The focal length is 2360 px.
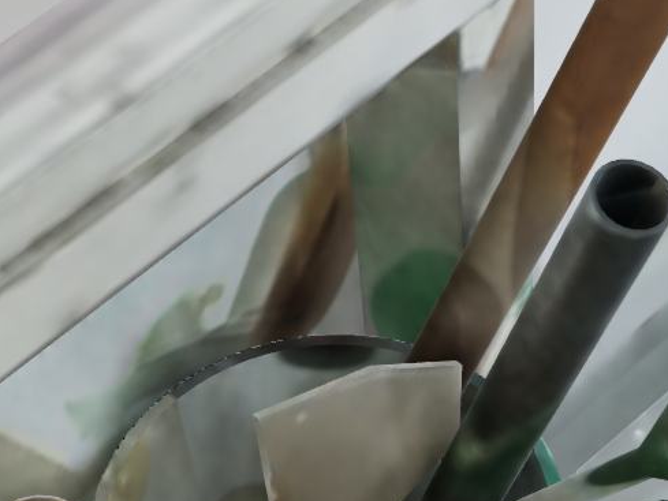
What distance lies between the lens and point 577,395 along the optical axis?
1255 millimetres

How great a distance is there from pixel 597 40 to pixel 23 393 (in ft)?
0.814

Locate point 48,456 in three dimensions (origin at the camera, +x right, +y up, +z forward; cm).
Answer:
(-11.0, -8.0, 91.2)

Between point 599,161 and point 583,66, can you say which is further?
point 599,161

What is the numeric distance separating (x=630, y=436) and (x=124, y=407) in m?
0.296

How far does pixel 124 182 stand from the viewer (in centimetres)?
74.1

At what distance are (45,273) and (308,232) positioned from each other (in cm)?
24.4

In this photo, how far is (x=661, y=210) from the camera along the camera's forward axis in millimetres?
760

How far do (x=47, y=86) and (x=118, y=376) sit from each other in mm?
211

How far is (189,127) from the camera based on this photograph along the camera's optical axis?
0.752m

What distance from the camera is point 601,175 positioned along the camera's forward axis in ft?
2.473

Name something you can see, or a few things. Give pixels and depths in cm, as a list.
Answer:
- plastic scraper (332, 460): 85.9 cm
- grey pipe (597, 284): 77.1 cm

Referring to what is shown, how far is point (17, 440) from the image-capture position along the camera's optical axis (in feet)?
2.921

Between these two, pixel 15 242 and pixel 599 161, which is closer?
pixel 15 242

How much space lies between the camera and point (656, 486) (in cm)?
110.5

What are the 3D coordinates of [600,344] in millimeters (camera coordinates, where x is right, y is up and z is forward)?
(141, -50, 1240)

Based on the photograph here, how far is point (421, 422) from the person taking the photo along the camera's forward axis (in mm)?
898
